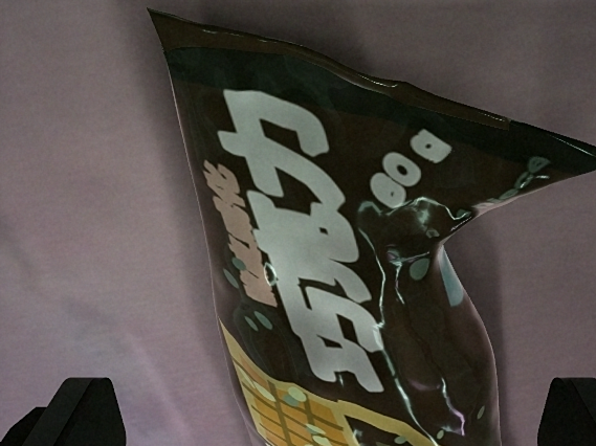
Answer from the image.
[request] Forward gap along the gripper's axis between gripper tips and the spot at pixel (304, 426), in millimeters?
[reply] 27 mm
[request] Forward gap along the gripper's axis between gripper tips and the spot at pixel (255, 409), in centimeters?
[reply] 3.6 cm
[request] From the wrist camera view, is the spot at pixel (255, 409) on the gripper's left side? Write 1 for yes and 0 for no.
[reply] 1
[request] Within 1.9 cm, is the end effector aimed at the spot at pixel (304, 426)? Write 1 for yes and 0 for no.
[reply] 0
